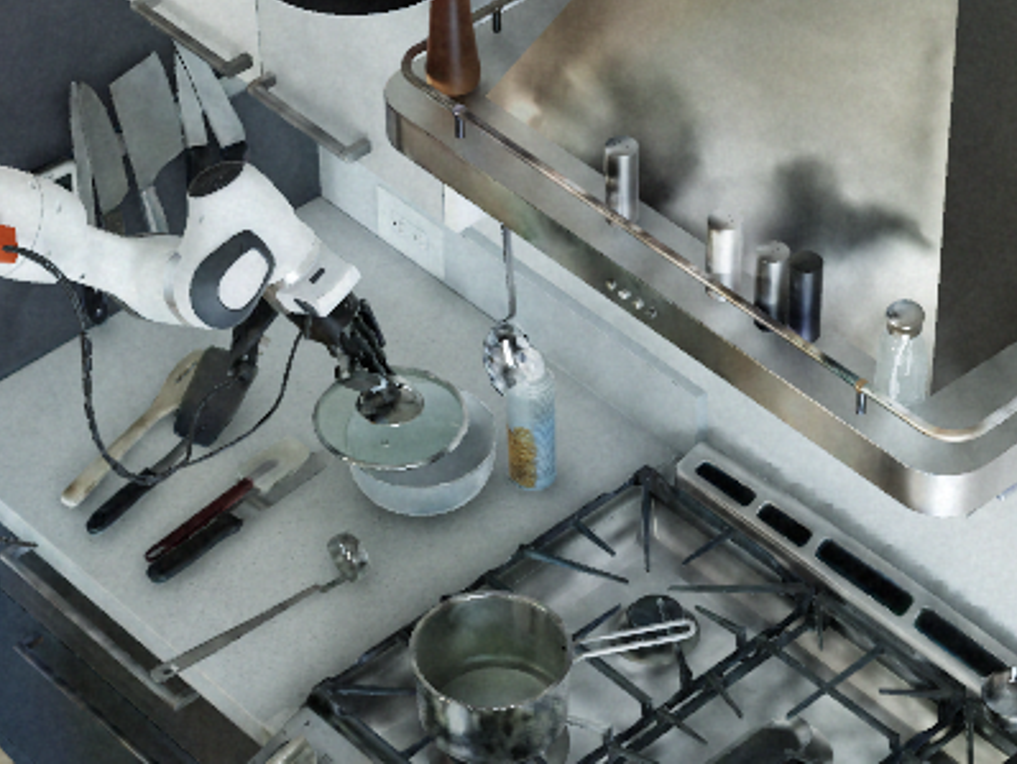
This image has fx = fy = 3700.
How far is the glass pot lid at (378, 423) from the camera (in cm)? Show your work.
Real span: about 17.4 cm
Edge pixels: (319, 440), (465, 400)
Span in pixels = sqrt((465 - 319)^2 + (440 - 400)^2) = 151 px
Depth = focal length * real span / span in pixels = 3700 * 17.4 / 151 = 426.4 cm
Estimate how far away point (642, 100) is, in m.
3.427
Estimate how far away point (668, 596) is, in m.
4.164
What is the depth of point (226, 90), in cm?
446.4
